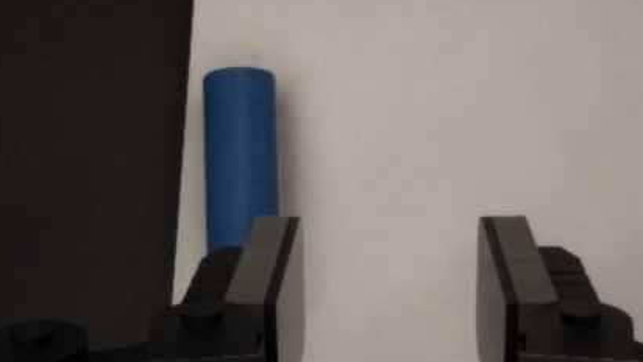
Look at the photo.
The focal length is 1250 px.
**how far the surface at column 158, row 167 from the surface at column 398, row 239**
It comes to 5.4 cm.

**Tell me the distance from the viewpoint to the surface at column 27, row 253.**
Maybe 26.5 cm.

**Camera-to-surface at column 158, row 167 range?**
I'd estimate 26.7 cm.

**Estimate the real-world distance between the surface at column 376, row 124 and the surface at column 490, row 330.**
Roughly 9.5 cm in a straight line.

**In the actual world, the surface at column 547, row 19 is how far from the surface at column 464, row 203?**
4.4 cm

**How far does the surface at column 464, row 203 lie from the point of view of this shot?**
Somewhere near 25.6 cm.

